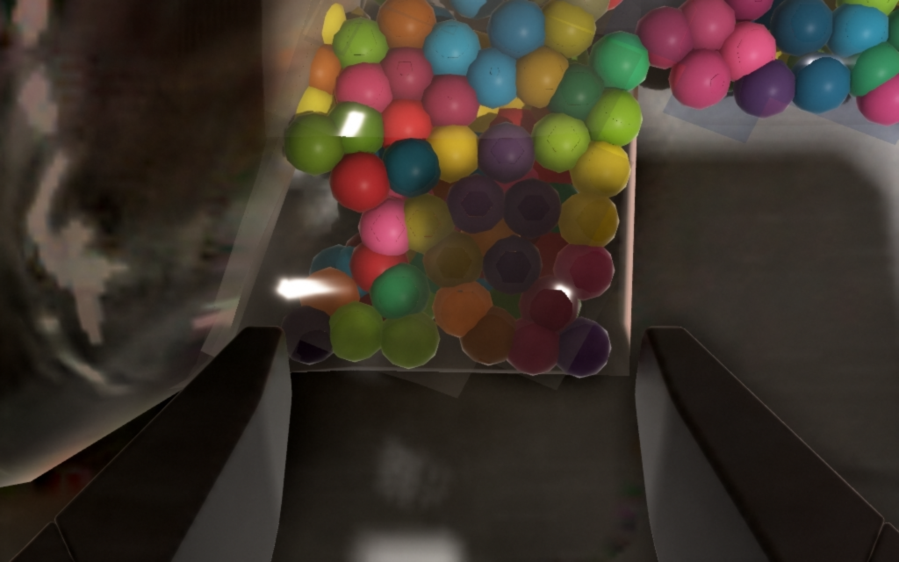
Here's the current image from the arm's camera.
Question: Forward gap along the approach axis between gripper tips and the spot at column 141, row 60 (cm)? No need to be exact. Spell it out.
Answer: one centimetre

Question: How far is the spot at column 141, row 60 displaced sideways from the gripper fingers (cm)? No need to be exact. Spell it out.
Answer: left three centimetres

Question: Fingertips to the spot at column 189, row 176: how far (cm)? No need to be exact. Spell it out.
Answer: four centimetres

Question: Gripper needs to go left or right to reach the spot at column 46, row 466?
Answer: left

